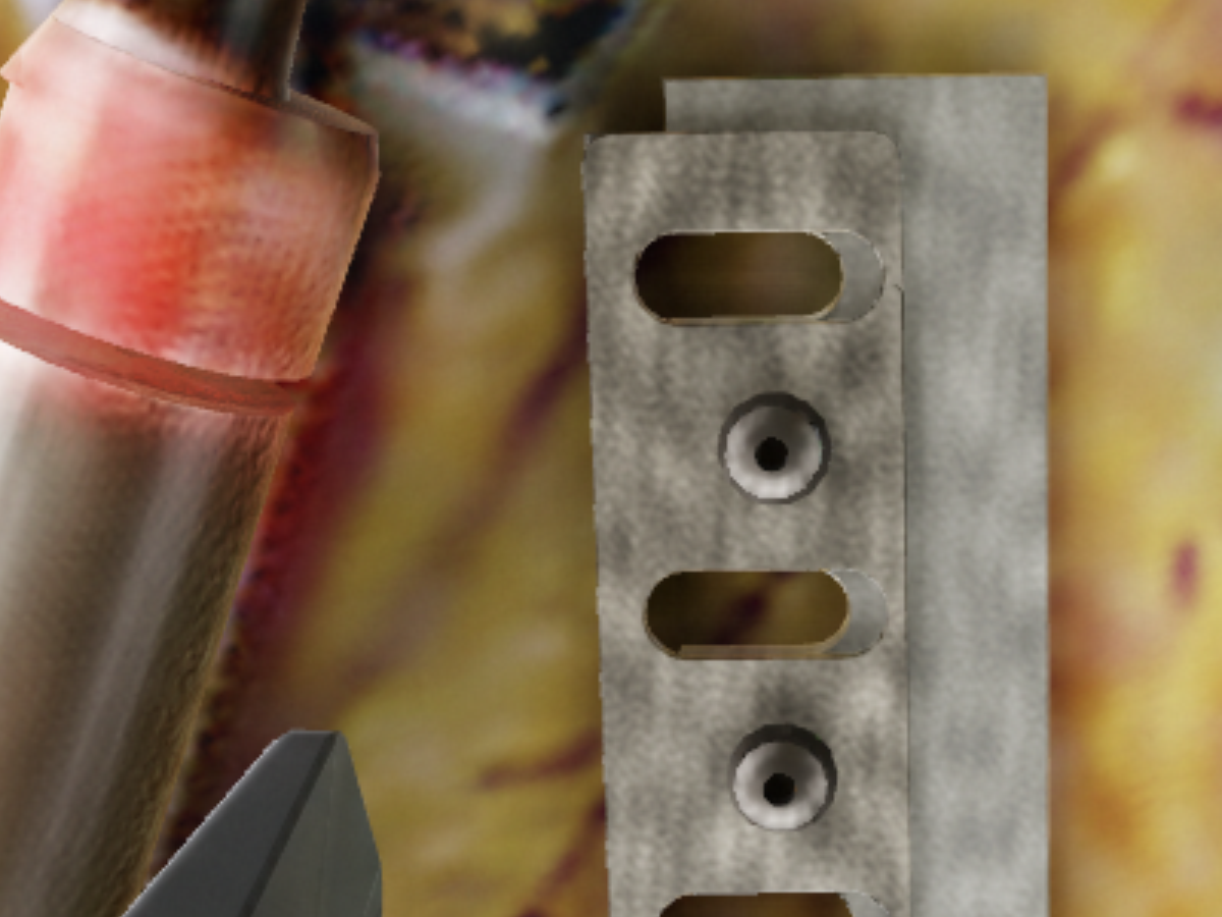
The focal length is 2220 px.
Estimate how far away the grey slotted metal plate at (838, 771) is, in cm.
17.3
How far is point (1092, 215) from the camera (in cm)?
17.1
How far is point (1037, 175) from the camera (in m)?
0.168
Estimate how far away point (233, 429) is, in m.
0.154
